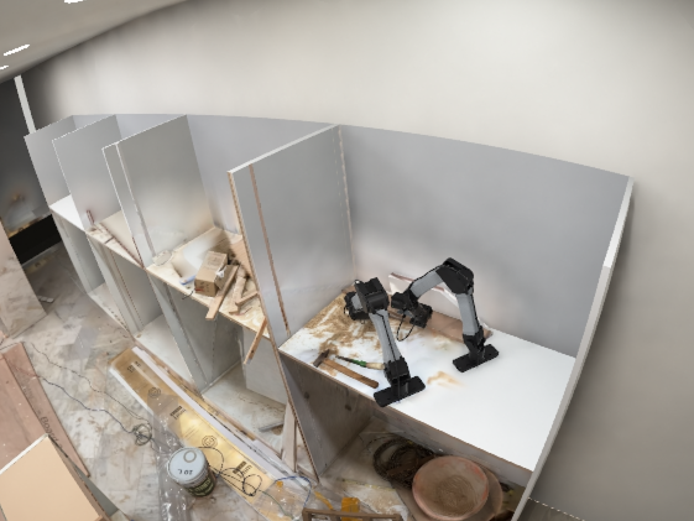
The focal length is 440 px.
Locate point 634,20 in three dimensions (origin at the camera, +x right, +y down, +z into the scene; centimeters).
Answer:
(81.8, -70.9, 95.3)

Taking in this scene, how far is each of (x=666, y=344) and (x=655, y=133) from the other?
2.665ft

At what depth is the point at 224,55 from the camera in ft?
6.863

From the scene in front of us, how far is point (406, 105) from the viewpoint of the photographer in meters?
1.614

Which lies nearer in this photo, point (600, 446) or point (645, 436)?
point (645, 436)

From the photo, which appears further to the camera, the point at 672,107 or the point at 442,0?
the point at 442,0

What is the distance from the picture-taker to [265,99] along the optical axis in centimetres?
207.3

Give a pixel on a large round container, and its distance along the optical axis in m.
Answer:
[453, 499], 2.290 m

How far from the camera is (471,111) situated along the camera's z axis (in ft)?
4.784

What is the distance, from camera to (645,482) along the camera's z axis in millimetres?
1675

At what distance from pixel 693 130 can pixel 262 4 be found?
1799 millimetres

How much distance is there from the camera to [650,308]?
52.76 inches

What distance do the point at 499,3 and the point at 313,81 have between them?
0.898 metres

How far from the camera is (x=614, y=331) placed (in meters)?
1.482

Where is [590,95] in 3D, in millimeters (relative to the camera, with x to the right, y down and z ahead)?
(751, -521, 1161)

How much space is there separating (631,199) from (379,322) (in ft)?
3.235

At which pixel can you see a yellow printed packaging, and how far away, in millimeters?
(223, 447), 2918 millimeters

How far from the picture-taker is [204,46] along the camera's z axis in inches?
84.74

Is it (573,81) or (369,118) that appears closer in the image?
(573,81)
